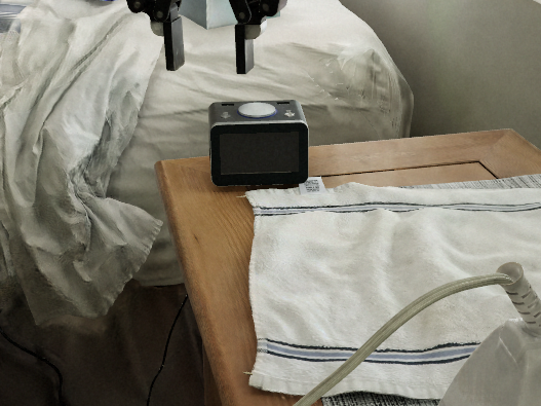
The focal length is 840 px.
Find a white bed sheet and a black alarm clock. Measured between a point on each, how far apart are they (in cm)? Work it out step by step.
White bed sheet: at (68, 240), depth ≈ 108.8 cm
Black alarm clock: at (265, 133), depth ≈ 83.8 cm
Gap across the image ≈ 26.5 cm
Depth gap = 108.8 − 83.8 = 25.0 cm
Straight-line distance = √(gap across the image² + depth gap²) = √(26.5² + 25.0²) = 36.4 cm
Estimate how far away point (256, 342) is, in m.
0.626
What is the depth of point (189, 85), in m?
1.179
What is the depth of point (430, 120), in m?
1.434
